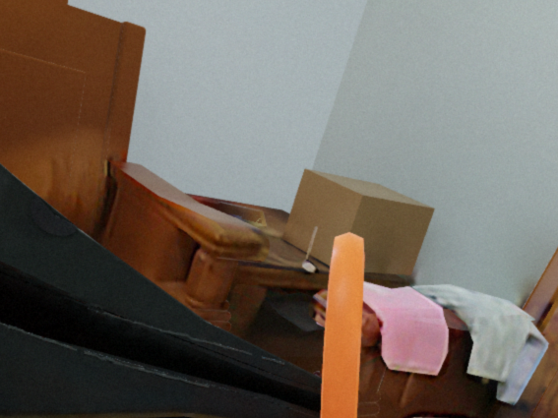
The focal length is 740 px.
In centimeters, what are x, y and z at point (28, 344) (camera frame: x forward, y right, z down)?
(13.4, -4.4, 2.4)

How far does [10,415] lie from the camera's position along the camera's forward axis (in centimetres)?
12.9

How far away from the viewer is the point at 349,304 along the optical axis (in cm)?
11.8

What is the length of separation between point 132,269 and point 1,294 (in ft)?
0.08

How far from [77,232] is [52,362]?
26mm

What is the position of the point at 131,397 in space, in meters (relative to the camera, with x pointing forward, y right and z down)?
(0.141, -0.027, 0.035)

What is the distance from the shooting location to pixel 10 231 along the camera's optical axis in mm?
139

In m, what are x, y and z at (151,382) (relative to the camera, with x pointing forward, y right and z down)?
(0.144, -0.024, 0.033)

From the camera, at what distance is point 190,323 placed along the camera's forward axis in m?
0.15

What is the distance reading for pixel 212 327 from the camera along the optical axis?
0.16 metres

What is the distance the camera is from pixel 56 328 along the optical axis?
0.16 m

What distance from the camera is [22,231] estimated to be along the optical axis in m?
0.14

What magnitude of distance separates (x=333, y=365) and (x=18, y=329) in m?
0.06

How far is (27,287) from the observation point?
0.467ft

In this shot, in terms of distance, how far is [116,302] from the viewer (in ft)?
0.48
